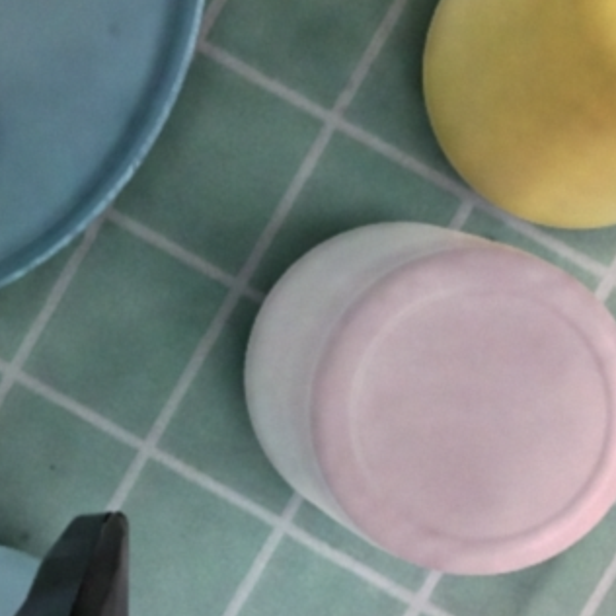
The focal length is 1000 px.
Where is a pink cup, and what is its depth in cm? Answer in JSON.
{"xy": [414, 361], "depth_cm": 16.8}
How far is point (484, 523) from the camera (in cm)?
16.9
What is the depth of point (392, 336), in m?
0.168
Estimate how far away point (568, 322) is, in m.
0.166
